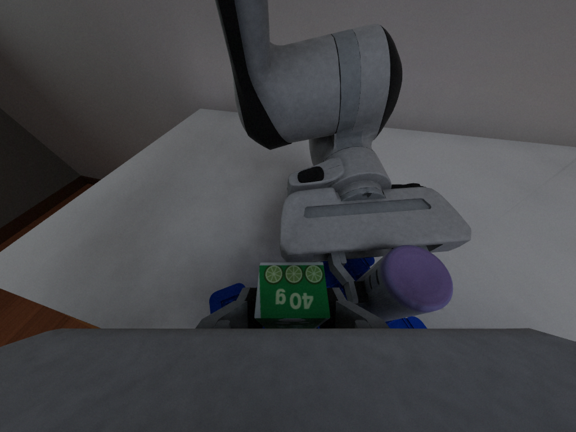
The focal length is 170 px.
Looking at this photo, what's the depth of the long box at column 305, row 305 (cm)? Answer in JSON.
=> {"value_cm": 8.1}
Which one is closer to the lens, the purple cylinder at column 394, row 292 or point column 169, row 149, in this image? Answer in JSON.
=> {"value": "purple cylinder at column 394, row 292"}
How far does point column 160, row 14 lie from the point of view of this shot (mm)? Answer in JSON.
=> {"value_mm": 572}
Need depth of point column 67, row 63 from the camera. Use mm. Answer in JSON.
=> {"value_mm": 788}
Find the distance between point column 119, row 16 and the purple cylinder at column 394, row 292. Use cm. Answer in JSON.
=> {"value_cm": 110.6}
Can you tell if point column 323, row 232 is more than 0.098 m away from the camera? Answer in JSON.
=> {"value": true}
